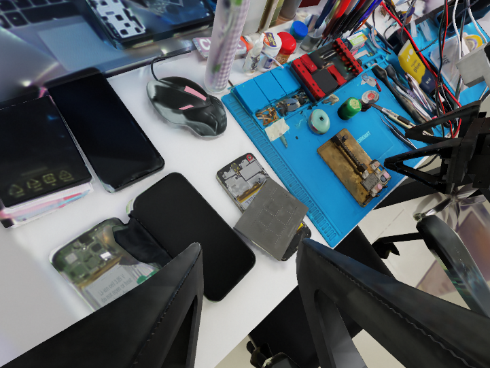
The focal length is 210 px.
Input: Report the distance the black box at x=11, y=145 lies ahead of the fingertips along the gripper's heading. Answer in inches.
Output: 6.7 in
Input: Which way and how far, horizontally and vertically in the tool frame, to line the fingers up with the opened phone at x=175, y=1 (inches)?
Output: left by 3.6 in, up by 7.0 in
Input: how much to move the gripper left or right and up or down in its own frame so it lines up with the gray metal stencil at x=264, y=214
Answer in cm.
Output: right by 3.8 cm, down by 9.0 cm
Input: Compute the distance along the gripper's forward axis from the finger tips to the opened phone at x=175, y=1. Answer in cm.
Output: 37.1 cm
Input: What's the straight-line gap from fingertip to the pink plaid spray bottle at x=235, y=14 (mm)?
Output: 272 mm
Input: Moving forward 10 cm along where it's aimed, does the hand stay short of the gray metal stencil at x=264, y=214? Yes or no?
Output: yes
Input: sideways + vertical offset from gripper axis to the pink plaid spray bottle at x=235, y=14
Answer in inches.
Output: left by 0.1 in, up by 5.1 in
